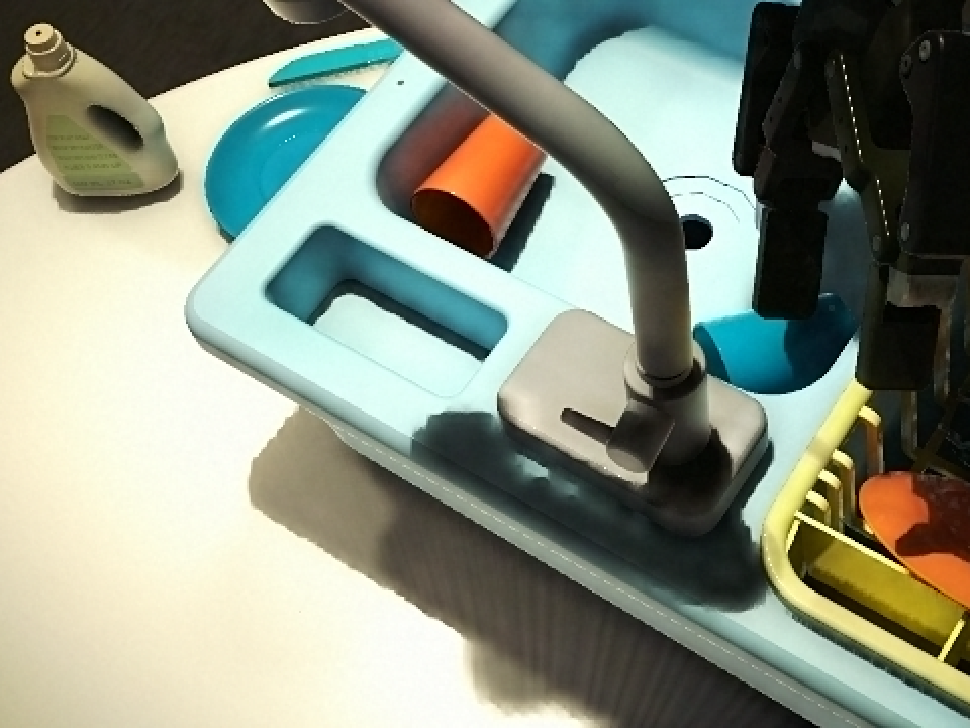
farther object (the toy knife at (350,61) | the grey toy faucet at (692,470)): the toy knife
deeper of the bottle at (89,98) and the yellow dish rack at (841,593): the bottle
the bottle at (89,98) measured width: 8 centimeters
